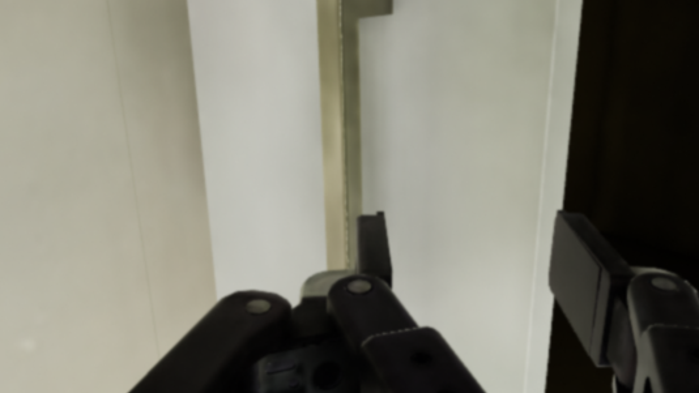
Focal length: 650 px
> How would the gripper need to translate, in its own coordinates, for its tips to touch the point at (588, 387)?
14.3 centimetres right, 24.2 centimetres down, 25.0 centimetres forward
> Robot hand: nearer to the point at (265, 174) or to the point at (301, 107)?
The point at (301, 107)
